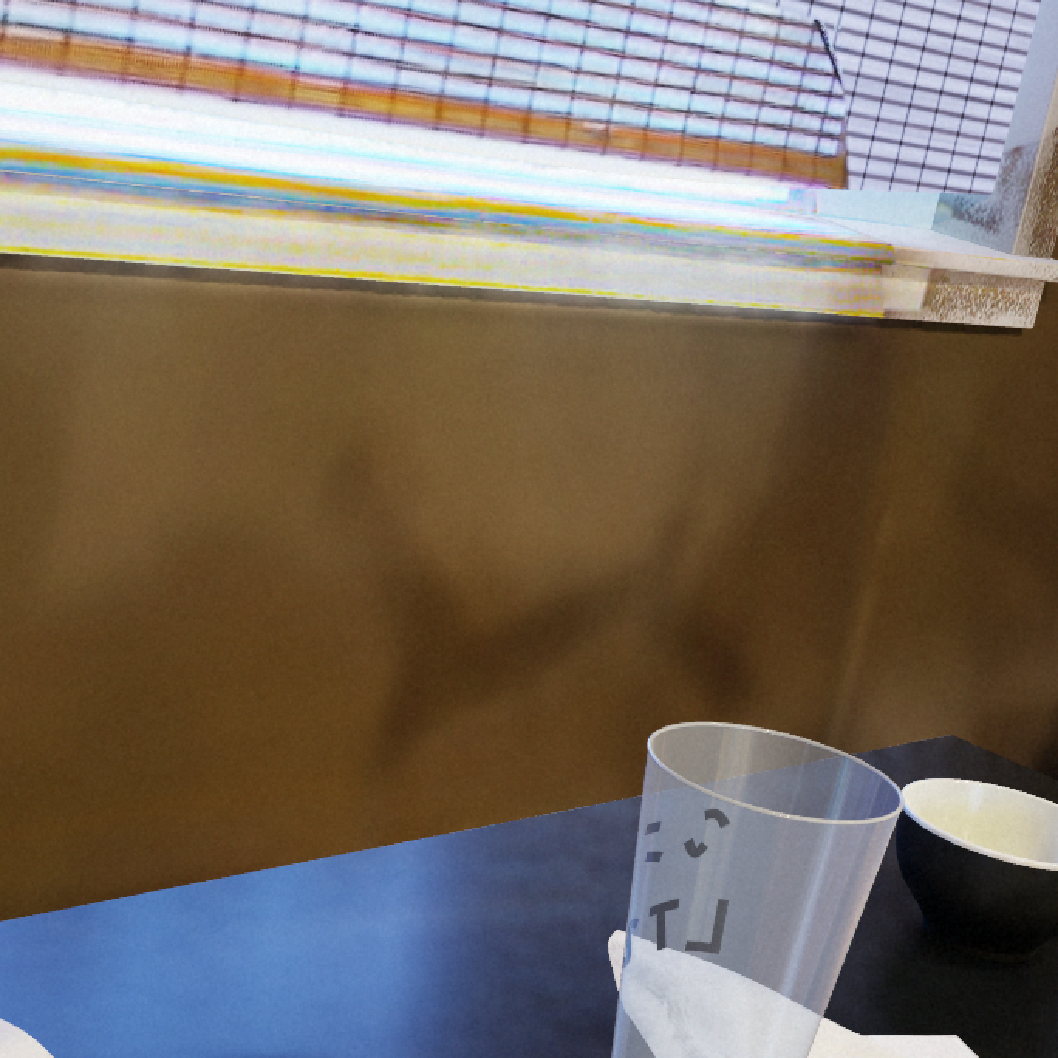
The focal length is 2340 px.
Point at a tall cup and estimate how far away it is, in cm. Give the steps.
Position in the image: (713, 914)
Edges: (622, 970), (830, 995)
Span in the image = sqrt((830 - 622)^2 + (995 - 970)^2) = 209 px
True span: about 7.4 cm
Depth = focal length * true span / span in the image = 2340 * 7.4 / 209 = 82.9 cm
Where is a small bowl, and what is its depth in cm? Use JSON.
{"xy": [973, 853], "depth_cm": 113.8}
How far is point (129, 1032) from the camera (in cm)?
90.4
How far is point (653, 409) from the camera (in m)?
2.169
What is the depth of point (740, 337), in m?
2.235
